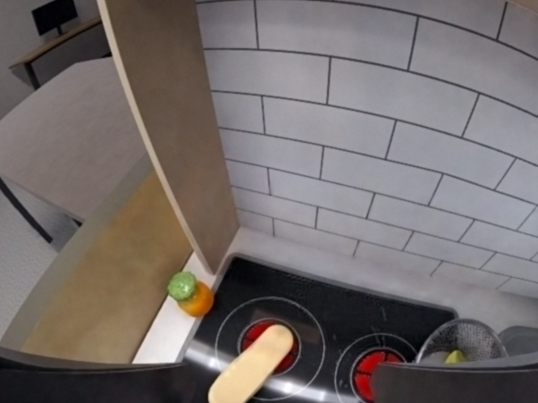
* **finger-to-pixel (111, 301) gap:** 19 cm
* **TCP to the mesh basket located at (425, 352) along tool axis:** 12 cm
* **claw tip to pixel (521, 188) distance:** 22 cm
* **distance, fingertips to the tan toy baguette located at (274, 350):** 16 cm
* **tool tip to pixel (179, 265):** 26 cm
